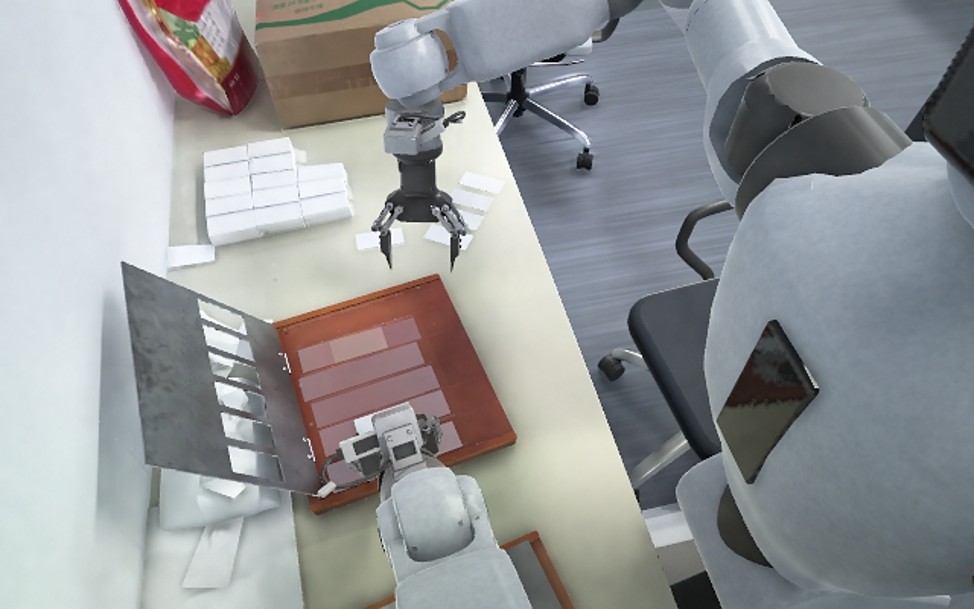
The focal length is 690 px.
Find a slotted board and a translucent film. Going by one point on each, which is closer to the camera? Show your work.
Slotted board: pixel (197, 420), depth ≈ 75.2 cm
Translucent film: pixel (384, 395), depth ≈ 94.6 cm
Depths: 75.2 < 94.6
Closer to the camera: slotted board
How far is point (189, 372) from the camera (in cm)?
79.3
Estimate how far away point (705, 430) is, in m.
1.26
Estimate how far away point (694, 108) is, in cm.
258.9
